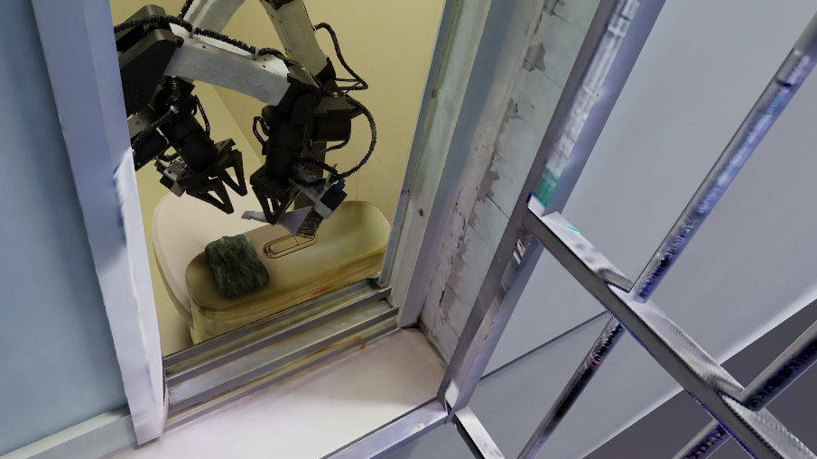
0.12m wide hole, the green cloth located at (x=227, y=252) pass or not
True or false? Answer: true
Compute the norm of the vector from the green cloth located at (x=227, y=252) to the brush located at (x=290, y=219). Report lengths in m. Answer: about 0.173m
